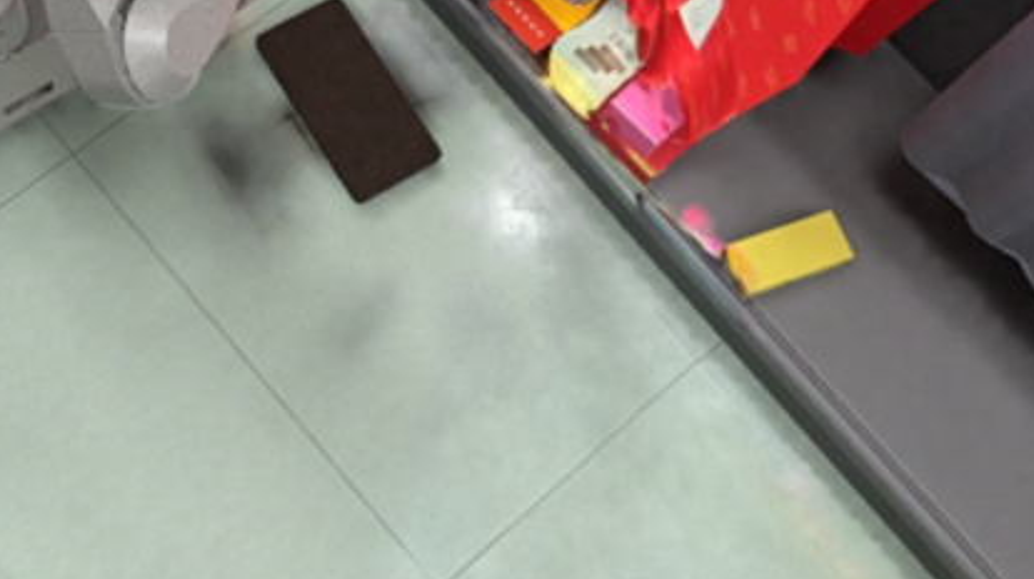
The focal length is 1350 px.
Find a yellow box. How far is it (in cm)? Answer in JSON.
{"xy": [743, 258], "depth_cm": 176.7}
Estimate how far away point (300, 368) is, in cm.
185.5
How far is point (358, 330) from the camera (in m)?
1.881
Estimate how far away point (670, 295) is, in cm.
194.0
